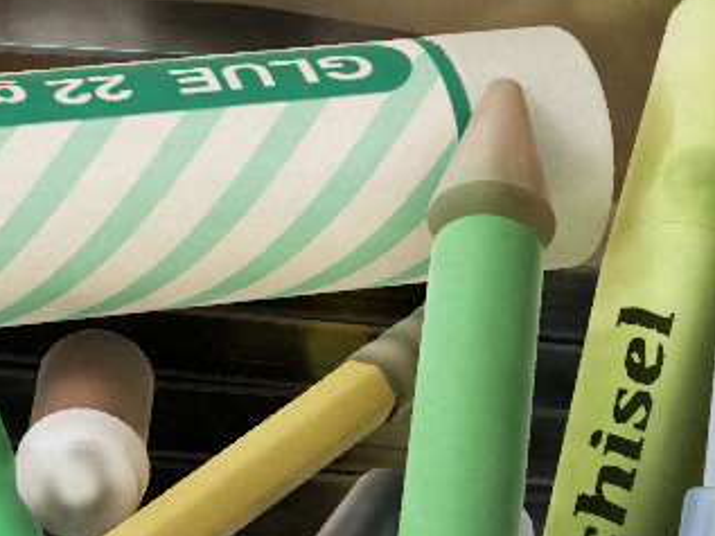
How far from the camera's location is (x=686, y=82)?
465mm

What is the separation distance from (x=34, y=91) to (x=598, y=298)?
0.065 meters

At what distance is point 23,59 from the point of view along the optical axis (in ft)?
1.638

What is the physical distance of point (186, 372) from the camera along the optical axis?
0.470 m

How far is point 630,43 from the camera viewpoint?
1.611 ft

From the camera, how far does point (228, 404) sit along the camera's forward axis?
18.20 inches

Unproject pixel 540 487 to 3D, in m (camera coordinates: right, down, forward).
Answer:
(0.021, 0.025, 0.486)

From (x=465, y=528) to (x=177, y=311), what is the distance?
0.248 ft

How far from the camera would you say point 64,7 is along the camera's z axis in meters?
0.473

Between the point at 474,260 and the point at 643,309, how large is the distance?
1.02 inches

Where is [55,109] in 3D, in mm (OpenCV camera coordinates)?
(-31, -16, 432)

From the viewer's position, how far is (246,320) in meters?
0.470

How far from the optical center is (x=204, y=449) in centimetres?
46.2

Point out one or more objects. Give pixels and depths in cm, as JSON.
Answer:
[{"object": "green pencil", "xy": [454, 442], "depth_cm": 41.1}, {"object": "glue stick", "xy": [177, 179], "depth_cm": 43.3}]
